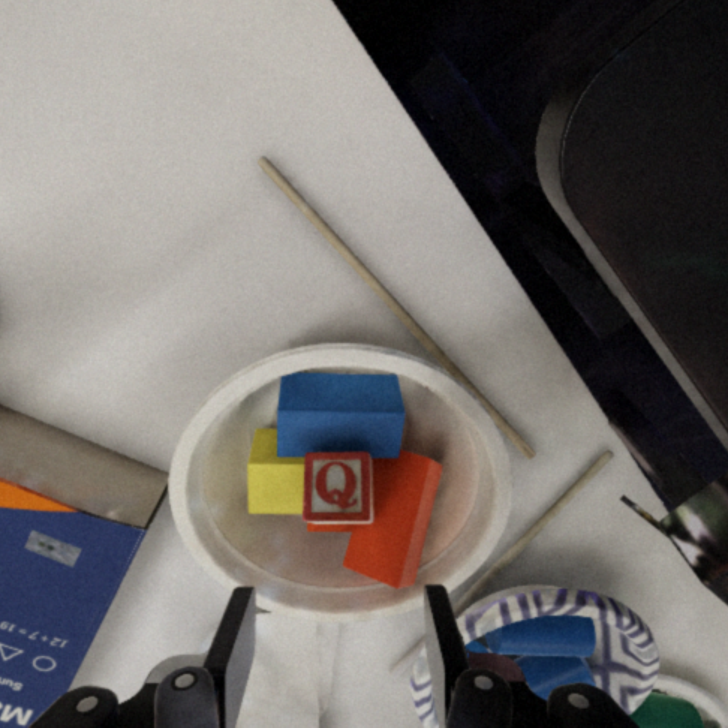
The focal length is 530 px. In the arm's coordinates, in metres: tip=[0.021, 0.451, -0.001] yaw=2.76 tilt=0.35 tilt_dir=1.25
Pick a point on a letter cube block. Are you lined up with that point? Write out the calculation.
Letter cube block: at (327, 472)
Spot straight below the gripper: (341, 429)
Error right in the image ≈ -0.006 m
Error up in the image ≈ -0.011 m
Image right, in the arm's axes = (cos(yaw), sin(yaw)) = (cos(2.76), sin(2.76)) = (-0.928, 0.372)
Image up, in the arm's axes = (-sin(yaw), cos(yaw)) = (-0.372, -0.928)
Move = error right × image right + error up × image up = -0.006 × (-0.928, 0.372) + (-0.011) × (-0.372, -0.928) = (0.010, 0.008) m
New position = tip + move = (0.021, 0.451) + (0.010, 0.008) = (0.031, 0.459) m
Distance to move = √(0.010² + 0.008²) = 0.013 m
Lined up (within 0.02 m)? 0.013 < 0.02, so yes
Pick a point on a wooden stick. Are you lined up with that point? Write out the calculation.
Wooden stick: at (501, 421)
Spot straight below the gripper: (341, 429)
Error right in the image ≈ 0.087 m
Error up in the image ≈ -0.019 m
Image right, in the arm's axes = (cos(yaw), sin(yaw)) = (cos(2.76), sin(2.76)) = (-0.928, 0.372)
Image up, in the arm's axes = (-sin(yaw), cos(yaw)) = (-0.372, -0.928)
Move = error right × image right + error up × image up = 0.087 × (-0.928, 0.372) + (-0.019) × (-0.372, -0.928) = (-0.074, 0.050) m
New position = tip + move = (0.021, 0.451) + (-0.074, 0.050) = (-0.053, 0.501) m
Distance to move = √((-0.074)² + 0.050²) = 0.089 m
Lined up (within 0.02 m)? 0.089 ≥ 0.02, so no
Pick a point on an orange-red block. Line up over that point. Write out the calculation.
Orange-red block: at (399, 528)
Spot straight below the gripper: (341, 429)
Error right in the image ≈ 0.027 m
Error up in the image ≈ -0.044 m
Image right, in the arm's axes = (cos(yaw), sin(yaw)) = (cos(2.76), sin(2.76)) = (-0.928, 0.372)
Image up, in the arm's axes = (-sin(yaw), cos(yaw)) = (-0.372, -0.928)
Move = error right × image right + error up × image up = 0.027 × (-0.928, 0.372) + (-0.044) × (-0.372, -0.928) = (-0.009, 0.051) m
New position = tip + move = (0.021, 0.451) + (-0.009, 0.051) = (0.012, 0.502) m
Distance to move = √((-0.009)² + 0.051²) = 0.052 m
Lined up to begin with (within 0.02 m)? 0.052 ≥ 0.02, so no
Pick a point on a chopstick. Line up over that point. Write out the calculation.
Chopstick: at (548, 516)
Spot straight below the gripper: (341, 429)
Error right in the image ≈ 0.123 m
Error up in the image ≈ -0.085 m
Image right, in the arm's axes = (cos(yaw), sin(yaw)) = (cos(2.76), sin(2.76)) = (-0.928, 0.372)
Image up, in the arm's axes = (-sin(yaw), cos(yaw)) = (-0.372, -0.928)
Move = error right × image right + error up × image up = 0.123 × (-0.928, 0.372) + (-0.085) × (-0.372, -0.928) = (-0.083, 0.125) m
New position = tip + move = (0.021, 0.451) + (-0.083, 0.125) = (-0.062, 0.576) m
Distance to move = √((-0.083)² + 0.125²) = 0.150 m
Lined up to begin with (within 0.02 m)? 0.150 ≥ 0.02, so no
